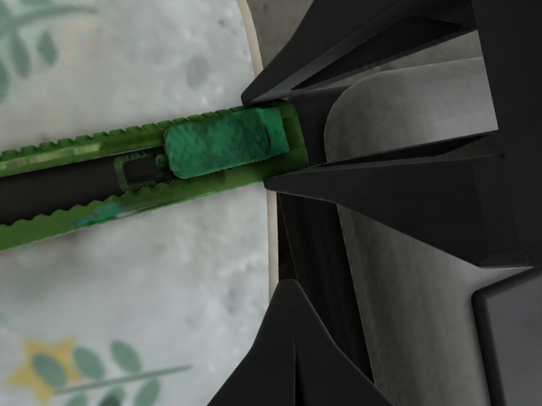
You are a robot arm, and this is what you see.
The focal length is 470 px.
At what distance from the camera does the point at 42,265 appear?
Options: 139 mm | 79 mm
139 mm

At what distance from the camera does the green utility knife at 241,152 appear?
Options: 64 mm | 272 mm | 31 mm | 132 mm
132 mm

At what distance from the camera does the point at 3,388 appear?
Options: 620 mm | 373 mm | 135 mm | 224 mm
135 mm

At what distance from the camera does the point at 141,100 appear?
Options: 291 mm | 151 mm
151 mm

